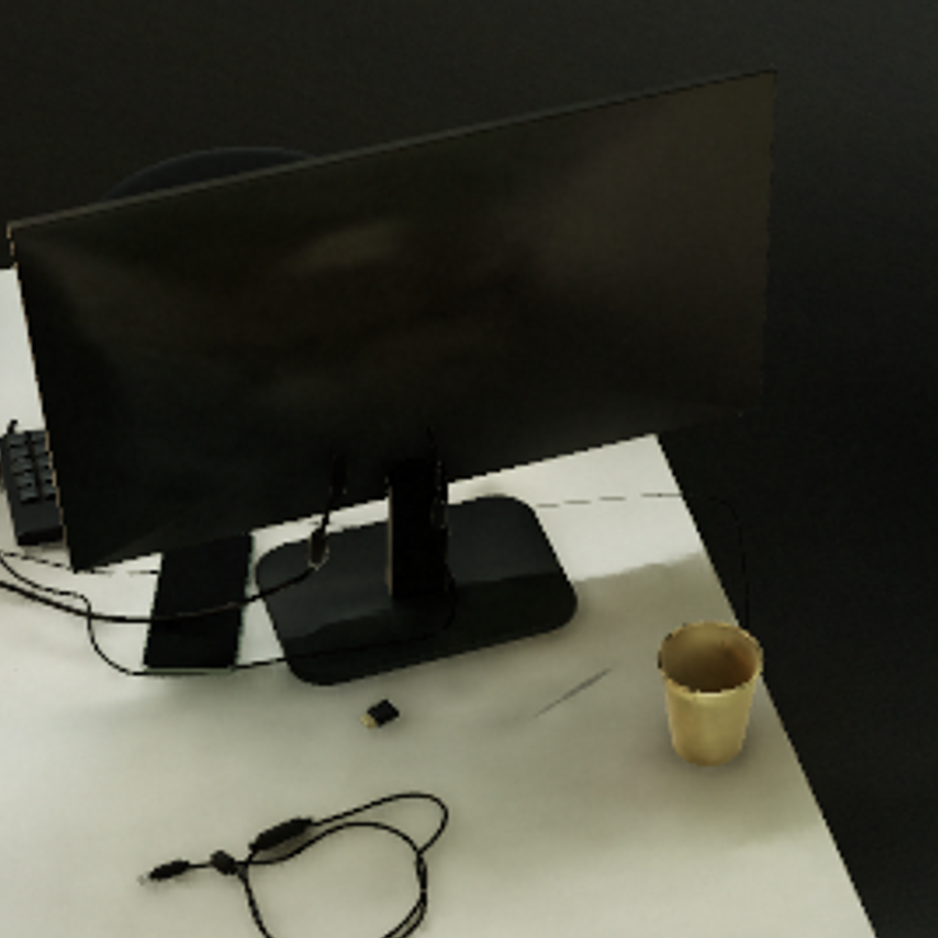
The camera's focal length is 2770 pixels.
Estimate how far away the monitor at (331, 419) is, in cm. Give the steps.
Physical span ≈ 54.9 cm
Endpoints: (53, 478), (762, 329)
Apparent span = √((762 − 53)² + (478 − 329)²) = 724 px
Depth = focal length × physical span ÷ apparent span = 2770 × 54.9 ÷ 724 = 210.0 cm
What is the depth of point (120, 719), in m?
2.077
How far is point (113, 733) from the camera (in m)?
2.066
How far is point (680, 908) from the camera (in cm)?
193.6
